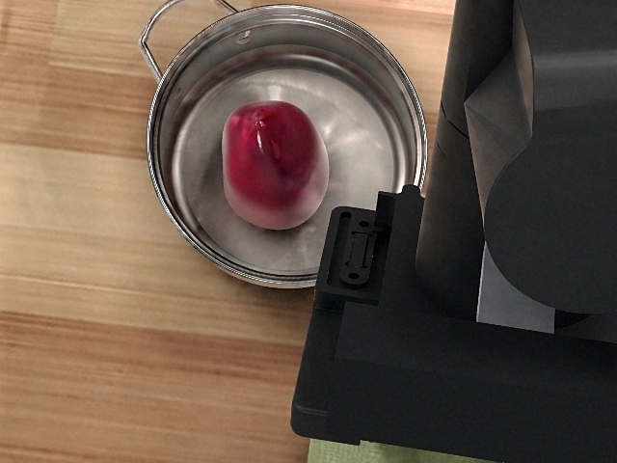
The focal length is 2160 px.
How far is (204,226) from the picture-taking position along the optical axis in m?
0.763

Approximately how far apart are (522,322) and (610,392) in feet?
0.113

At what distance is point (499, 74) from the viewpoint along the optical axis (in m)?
0.543

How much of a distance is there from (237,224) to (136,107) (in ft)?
0.189

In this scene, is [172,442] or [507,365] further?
[172,442]

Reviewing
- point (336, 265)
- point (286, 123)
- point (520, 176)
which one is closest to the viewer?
point (520, 176)

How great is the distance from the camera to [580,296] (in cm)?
53.3

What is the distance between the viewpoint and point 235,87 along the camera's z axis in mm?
777

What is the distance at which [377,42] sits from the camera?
29.47 inches

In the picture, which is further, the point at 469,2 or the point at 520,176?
the point at 469,2

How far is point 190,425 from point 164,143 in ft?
0.328

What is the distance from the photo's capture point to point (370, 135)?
2.533ft

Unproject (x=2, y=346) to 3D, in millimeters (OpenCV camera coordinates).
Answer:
(-107, 40, 754)

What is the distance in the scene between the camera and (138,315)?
2.483 feet

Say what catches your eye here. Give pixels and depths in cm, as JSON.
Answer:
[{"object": "red rounded cone", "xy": [291, 158], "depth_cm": 73.1}]

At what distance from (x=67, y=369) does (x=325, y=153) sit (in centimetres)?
11.7

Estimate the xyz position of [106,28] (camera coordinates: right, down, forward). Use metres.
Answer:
(-0.073, -0.074, 0.785)

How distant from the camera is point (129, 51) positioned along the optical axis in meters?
0.782
